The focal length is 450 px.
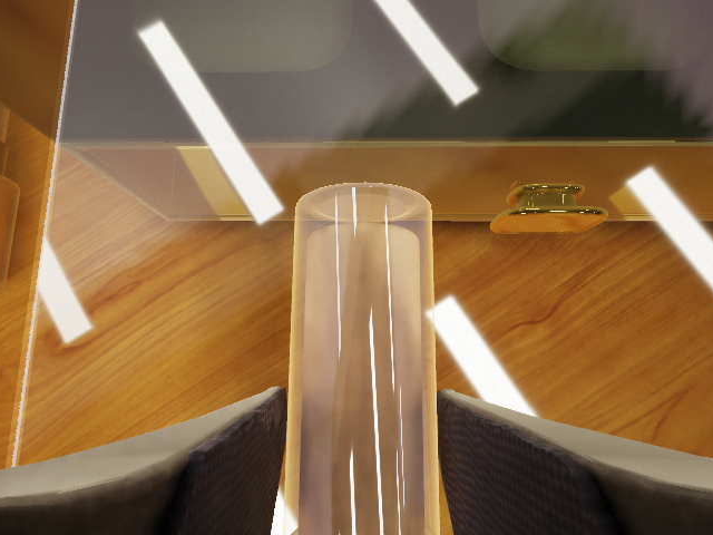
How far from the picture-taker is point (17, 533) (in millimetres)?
21

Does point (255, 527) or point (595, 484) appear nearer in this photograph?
point (595, 484)

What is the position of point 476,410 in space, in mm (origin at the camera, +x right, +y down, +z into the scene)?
(19, 24, 73)

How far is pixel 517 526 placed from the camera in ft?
0.175

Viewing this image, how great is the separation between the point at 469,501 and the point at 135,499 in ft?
0.190

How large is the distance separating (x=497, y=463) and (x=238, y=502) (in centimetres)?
3.4

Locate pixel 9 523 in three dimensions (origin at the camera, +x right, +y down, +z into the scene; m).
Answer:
(-0.016, 0.012, 0.020)

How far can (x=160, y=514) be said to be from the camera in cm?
3.7

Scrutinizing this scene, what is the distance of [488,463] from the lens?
6.3cm

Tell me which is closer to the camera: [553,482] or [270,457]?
[553,482]

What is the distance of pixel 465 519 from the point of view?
0.076 meters

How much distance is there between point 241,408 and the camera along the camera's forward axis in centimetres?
6.9

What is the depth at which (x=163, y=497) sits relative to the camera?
37mm

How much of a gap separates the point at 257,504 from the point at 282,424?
0.024 meters

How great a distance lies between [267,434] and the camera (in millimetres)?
77

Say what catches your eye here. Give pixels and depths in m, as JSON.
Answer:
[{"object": "beige concealer tube", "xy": [358, 409], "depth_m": 0.080}]
